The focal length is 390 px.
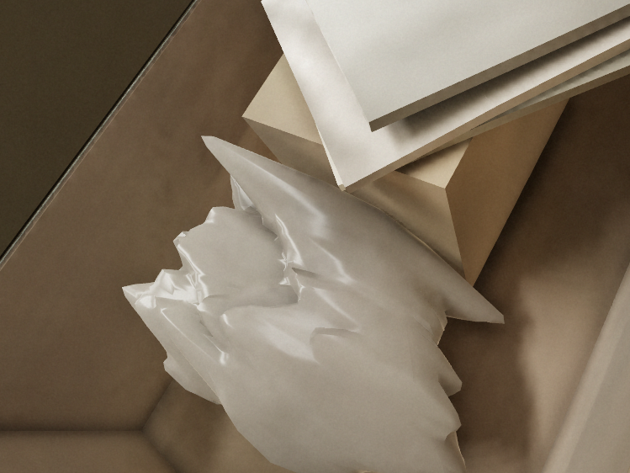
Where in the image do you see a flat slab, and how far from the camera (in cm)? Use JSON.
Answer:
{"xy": [626, 62], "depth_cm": 8.1}

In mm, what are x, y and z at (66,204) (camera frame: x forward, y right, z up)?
(137, -87, 11)

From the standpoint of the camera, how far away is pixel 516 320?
0.154m

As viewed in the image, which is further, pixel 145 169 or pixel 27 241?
pixel 145 169

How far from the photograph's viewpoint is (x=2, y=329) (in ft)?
0.444

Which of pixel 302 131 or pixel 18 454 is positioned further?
pixel 18 454

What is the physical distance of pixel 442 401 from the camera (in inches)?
4.17

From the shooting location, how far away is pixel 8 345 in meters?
0.139

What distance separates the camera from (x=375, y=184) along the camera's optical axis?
0.368 ft

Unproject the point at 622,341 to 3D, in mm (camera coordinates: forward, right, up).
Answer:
(92, 72, -25)

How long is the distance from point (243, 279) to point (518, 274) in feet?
0.371

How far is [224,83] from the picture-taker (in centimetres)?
16.9

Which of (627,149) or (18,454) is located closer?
(18,454)

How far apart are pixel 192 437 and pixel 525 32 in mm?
204

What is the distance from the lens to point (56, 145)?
0.134 meters

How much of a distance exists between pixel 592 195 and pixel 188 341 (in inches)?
6.47

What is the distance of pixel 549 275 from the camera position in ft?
0.511

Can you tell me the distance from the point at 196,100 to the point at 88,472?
15.3 centimetres
